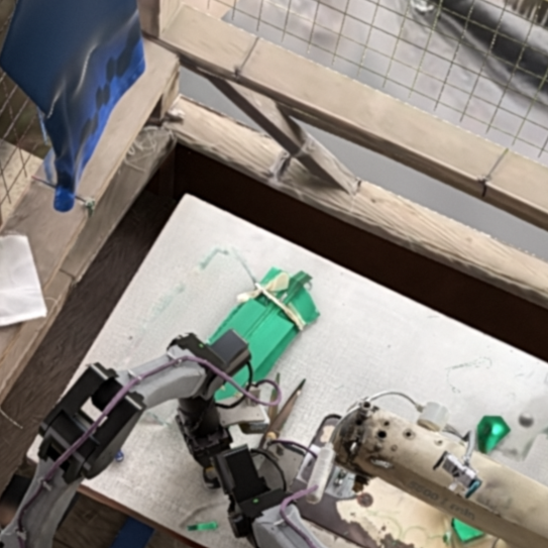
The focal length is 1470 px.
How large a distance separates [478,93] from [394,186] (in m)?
0.38

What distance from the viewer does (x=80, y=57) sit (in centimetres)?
219.4

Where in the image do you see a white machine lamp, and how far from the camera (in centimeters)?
[430, 415], 213.2 centimeters

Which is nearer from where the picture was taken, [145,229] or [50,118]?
[50,118]

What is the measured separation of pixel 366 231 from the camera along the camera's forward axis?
9.573 feet

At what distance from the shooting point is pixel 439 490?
2.08 m

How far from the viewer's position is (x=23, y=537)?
197.8 centimetres

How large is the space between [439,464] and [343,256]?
3.466 feet

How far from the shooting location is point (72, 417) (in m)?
1.89

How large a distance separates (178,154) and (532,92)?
1107mm

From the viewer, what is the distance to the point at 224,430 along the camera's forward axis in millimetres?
2202

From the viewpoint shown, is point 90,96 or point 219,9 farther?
point 219,9

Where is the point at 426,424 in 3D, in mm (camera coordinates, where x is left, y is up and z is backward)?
(-221, -218, -2126)

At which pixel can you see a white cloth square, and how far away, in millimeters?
[5,272], 2342 millimeters

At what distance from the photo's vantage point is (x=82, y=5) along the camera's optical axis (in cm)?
215.6

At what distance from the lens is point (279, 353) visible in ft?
7.81

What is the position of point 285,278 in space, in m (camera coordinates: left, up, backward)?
(-0.018, -0.007, -2.418)

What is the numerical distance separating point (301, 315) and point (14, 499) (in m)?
0.70

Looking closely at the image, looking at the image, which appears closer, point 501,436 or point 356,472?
point 356,472

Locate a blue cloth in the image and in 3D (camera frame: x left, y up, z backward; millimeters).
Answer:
(79, 88), at (295, 281, -2240)
